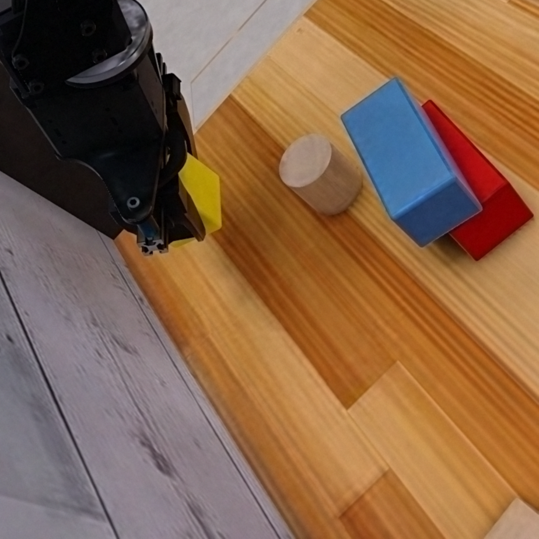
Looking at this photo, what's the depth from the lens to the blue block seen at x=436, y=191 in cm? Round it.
31
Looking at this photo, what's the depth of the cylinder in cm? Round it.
39
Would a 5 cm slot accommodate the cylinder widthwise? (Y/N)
Y
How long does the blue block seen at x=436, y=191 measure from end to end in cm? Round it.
6
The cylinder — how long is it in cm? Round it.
4
